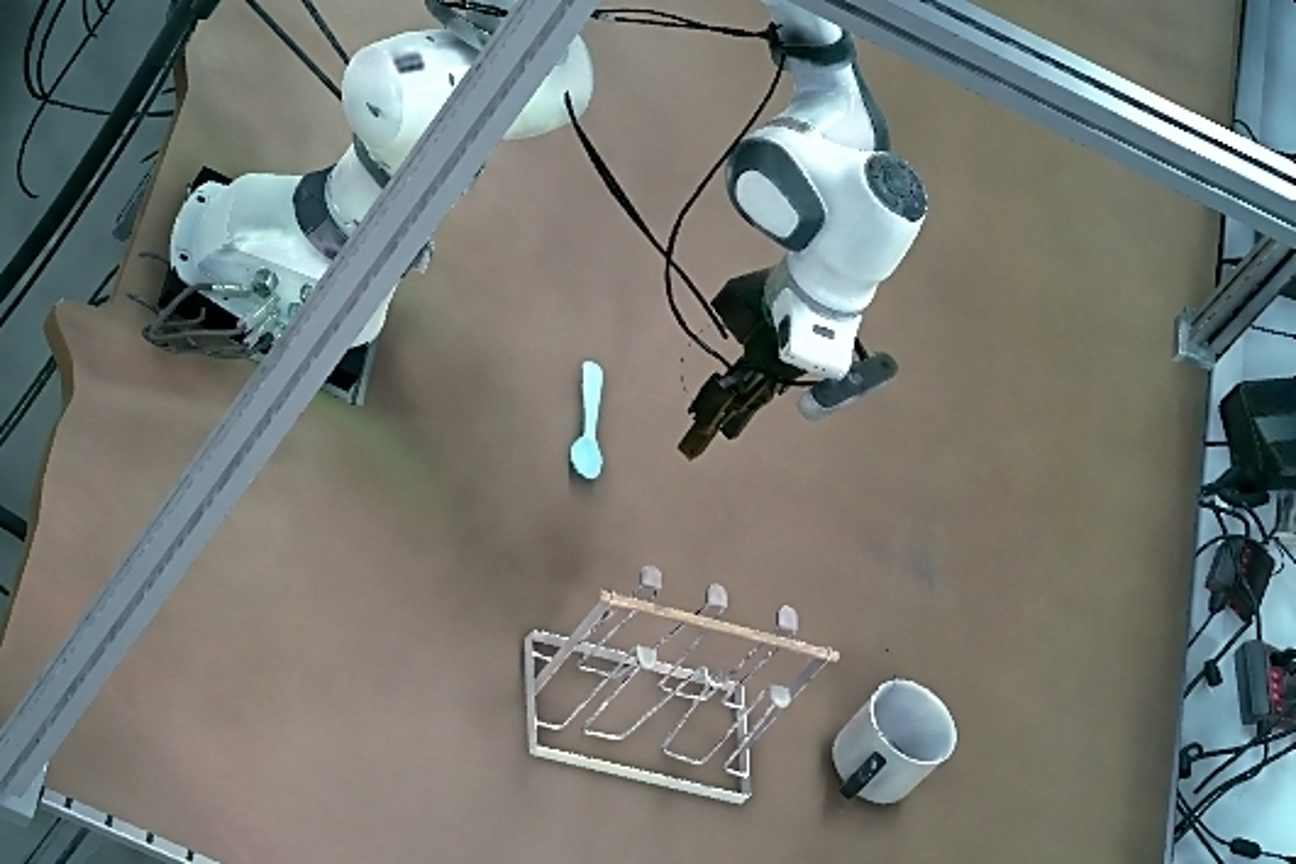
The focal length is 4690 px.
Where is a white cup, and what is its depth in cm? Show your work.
Location: (911, 740)
Edges: (856, 712), (922, 778)
Apparent size = sqrt((922 - 856)^2 + (778 - 712)^2) = 93 px
True size: about 8.8 cm
Depth = focal length * true size / apparent size = 4690 * 8.8 / 93 = 443.8 cm
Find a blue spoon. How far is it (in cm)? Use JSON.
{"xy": [591, 462], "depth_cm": 460.0}
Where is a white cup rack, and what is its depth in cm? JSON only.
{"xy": [787, 613], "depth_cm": 437.5}
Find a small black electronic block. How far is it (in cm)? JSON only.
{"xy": [1214, 579], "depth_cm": 491.8}
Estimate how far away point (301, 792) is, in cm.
420.6
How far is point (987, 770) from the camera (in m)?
4.610
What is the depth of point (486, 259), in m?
4.701
